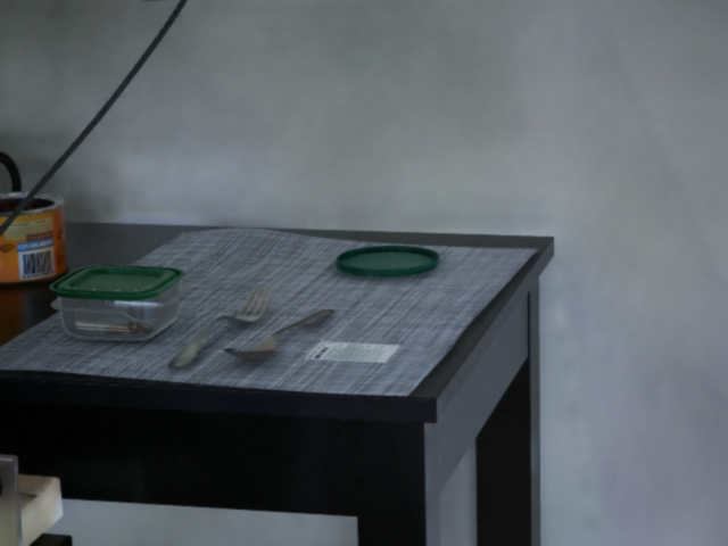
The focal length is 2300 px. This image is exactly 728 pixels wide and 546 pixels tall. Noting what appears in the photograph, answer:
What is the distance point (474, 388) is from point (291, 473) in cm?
21.2

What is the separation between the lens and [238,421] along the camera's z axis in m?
1.627

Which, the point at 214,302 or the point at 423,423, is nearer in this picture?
the point at 423,423

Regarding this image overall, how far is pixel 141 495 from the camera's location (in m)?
1.659

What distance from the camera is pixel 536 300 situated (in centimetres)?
203.2

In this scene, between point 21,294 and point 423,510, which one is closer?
point 423,510

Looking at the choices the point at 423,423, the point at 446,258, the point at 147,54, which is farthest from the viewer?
the point at 446,258

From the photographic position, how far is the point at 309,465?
5.322ft

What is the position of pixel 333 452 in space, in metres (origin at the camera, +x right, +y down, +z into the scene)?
(-0.021, 0.126, 1.615)

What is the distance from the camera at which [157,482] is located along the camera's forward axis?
165.4 centimetres

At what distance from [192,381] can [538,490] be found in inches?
21.62

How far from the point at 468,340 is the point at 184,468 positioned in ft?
0.772

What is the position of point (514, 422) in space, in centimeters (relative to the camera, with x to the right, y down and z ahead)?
(13.3, 13.2, 202.9)

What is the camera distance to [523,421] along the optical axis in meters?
2.027

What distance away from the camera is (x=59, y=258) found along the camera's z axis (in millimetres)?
1937

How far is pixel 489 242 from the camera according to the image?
202.7 cm

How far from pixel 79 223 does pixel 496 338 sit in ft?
1.572

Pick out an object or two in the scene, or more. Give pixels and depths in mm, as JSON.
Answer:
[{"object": "silver spoon", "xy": [266, 348], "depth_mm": 1686}, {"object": "green square lid", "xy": [145, 283], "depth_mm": 1749}, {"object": "green round dish", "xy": [370, 256], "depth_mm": 1969}, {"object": "small clear lunchbox", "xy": [160, 307], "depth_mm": 1726}, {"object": "fork", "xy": [193, 346], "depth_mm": 1681}]
